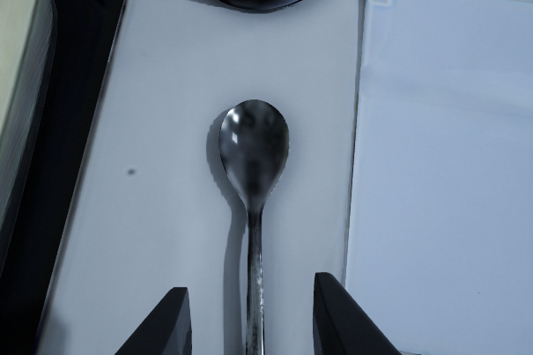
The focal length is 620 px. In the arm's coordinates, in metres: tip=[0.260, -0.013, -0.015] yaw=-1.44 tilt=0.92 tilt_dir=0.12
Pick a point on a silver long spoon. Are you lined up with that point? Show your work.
Silver long spoon: pixel (258, 146)
Where the gripper would land if it went straight down: (252, 352)
Offset right in the image ≈ 0.003 m
Offset up in the image ≈ 0.074 m
Image right, in the arm's axes = (cos(yaw), sin(yaw)) = (cos(-1.44), sin(-1.44)) = (0.130, -0.991)
Image up, in the arm's axes = (-sin(yaw), cos(yaw)) = (0.991, 0.130)
Move = offset right × image right + offset up × image up = 0.003 × (0.130, -0.991) + 0.074 × (0.991, 0.130) = (0.074, 0.007) m
Target = tip + move = (0.260, -0.013) + (0.074, 0.007) = (0.334, -0.006) m
Distance to move = √(0.074² + 0.007²) = 0.074 m
Lined up (within 0.02 m)? 0.074 ≥ 0.02, so no
